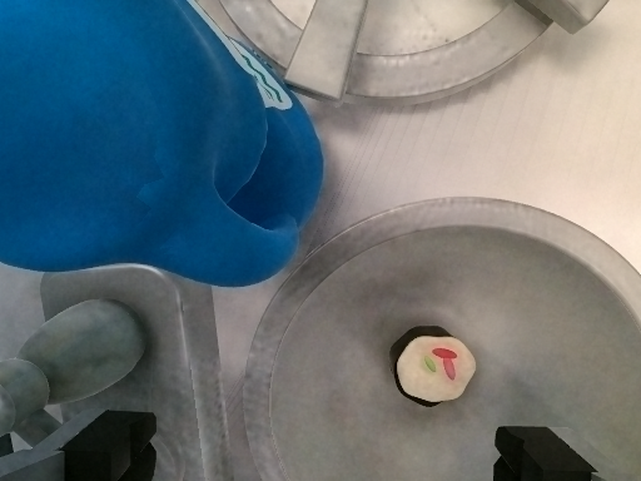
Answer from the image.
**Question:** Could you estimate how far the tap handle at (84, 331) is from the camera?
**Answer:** roughly 10.4 cm

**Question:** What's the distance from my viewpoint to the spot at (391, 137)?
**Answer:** roughly 12.5 cm

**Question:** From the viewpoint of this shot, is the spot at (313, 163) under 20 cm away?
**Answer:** yes

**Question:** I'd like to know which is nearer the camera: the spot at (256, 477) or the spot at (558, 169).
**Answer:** the spot at (558, 169)

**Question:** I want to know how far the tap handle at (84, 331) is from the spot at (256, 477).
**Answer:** roughly 9.2 cm

